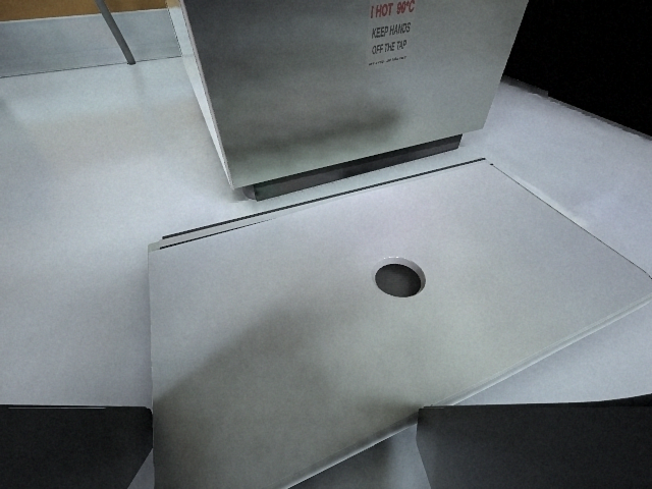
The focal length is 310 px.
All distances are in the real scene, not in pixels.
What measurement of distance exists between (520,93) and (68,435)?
39.8cm

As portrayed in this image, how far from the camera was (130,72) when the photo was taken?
1.184 feet

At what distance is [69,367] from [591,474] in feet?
0.503

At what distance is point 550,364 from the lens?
117 mm

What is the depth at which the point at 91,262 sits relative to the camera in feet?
0.506

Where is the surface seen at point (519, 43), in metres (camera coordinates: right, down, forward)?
(0.192, -0.200, 0.305)

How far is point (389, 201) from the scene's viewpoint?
0.486 feet

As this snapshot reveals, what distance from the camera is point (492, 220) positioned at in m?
0.138

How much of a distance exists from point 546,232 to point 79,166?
287 millimetres

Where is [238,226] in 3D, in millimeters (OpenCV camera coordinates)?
(-39, -8, 137)

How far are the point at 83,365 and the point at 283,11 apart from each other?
0.161m

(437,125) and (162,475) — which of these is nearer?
(162,475)

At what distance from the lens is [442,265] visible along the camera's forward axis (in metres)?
0.121

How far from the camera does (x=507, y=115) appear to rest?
0.272 m

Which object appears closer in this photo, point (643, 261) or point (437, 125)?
point (643, 261)

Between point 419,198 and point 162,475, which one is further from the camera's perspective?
point 419,198

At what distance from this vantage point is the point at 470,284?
0.374 ft
